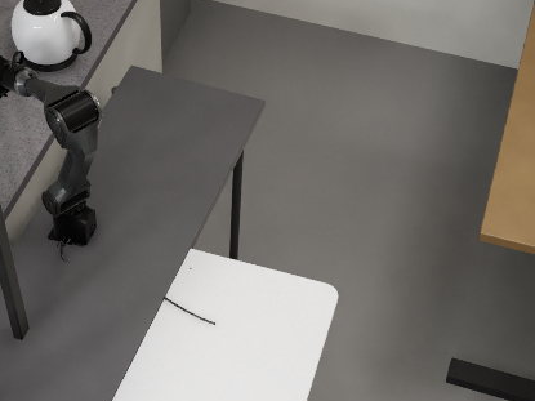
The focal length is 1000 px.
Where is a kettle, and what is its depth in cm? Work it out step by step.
Location: (41, 47)
Edges: (20, 0), (72, 63)
Span in pixels = sqrt((72 - 20)^2 + (63 - 0)^2) = 82 px
Physical span ≈ 19.7 cm
Depth = focal length * physical span / span in pixels = 1000 * 19.7 / 82 = 240.2 cm
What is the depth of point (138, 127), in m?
2.519
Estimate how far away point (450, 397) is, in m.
2.923
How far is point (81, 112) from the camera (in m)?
1.947
